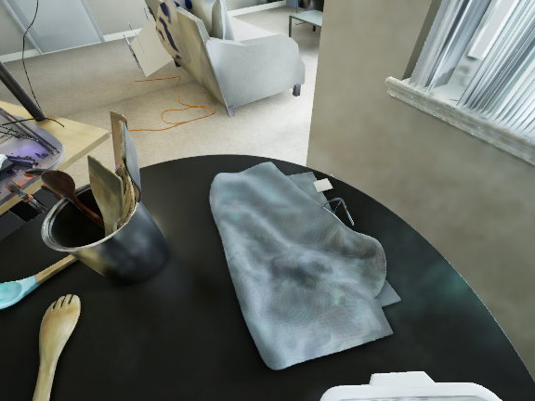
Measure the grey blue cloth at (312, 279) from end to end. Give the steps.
Actual size ≈ 41.5 cm
Endpoints: (274, 165), (337, 352)
Size in pixels = sqrt((337 - 274)^2 + (352 - 165)^2) = 197 px
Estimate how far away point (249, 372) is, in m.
0.357
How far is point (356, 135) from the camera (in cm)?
92.0
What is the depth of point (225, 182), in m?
0.578
